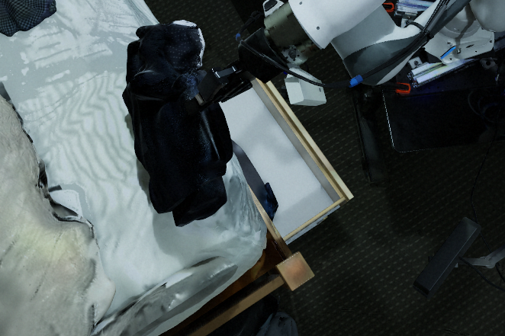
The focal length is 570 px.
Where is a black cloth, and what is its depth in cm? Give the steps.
Location: (189, 170)
Edges: (149, 25), (203, 219)
Apparent size = √((203 - 149)² + (219 - 25)²) = 201 px
True size ≈ 35.8 cm
Distance = focal length × true size / apparent size = 570 × 35.8 / 201 = 101.5 cm
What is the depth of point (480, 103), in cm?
162.1
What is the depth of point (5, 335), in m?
1.007
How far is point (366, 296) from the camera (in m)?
2.180
